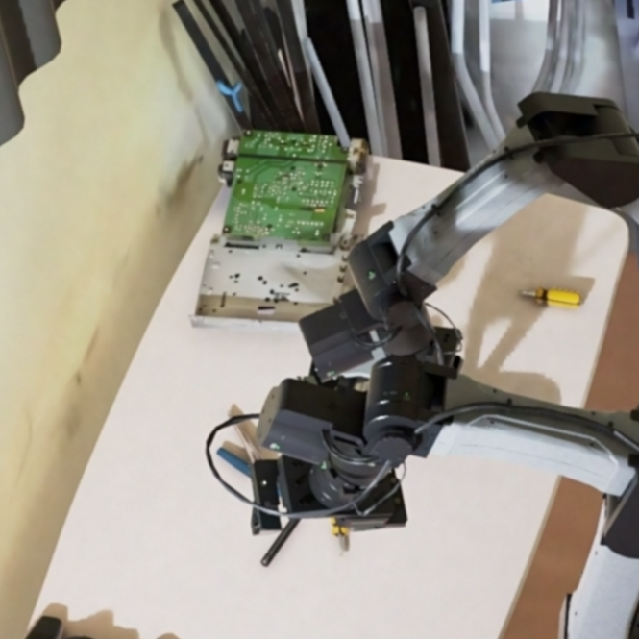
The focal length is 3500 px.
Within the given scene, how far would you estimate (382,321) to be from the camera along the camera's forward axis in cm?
348.8

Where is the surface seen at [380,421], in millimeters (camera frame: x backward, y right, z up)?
(-3054, 53, -89)

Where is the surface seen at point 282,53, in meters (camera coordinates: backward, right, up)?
(-4.223, -0.045, 0.321)

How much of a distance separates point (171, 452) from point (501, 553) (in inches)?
14.90

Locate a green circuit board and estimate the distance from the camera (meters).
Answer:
(298, 200), 3.846 meters

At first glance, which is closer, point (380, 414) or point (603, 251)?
point (380, 414)

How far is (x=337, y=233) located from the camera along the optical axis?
12.609 ft

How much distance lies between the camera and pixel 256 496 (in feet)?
10.524

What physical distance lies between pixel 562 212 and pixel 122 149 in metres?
0.494

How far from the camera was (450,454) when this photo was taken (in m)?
3.093

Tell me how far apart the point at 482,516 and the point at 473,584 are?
0.275 feet

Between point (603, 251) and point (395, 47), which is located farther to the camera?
point (395, 47)

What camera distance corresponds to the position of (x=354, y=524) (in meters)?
3.219

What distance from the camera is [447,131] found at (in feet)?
14.177

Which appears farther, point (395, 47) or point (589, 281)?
point (395, 47)

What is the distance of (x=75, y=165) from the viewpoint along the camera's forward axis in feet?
11.930

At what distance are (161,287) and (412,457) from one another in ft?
1.456

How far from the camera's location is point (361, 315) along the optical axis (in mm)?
3498
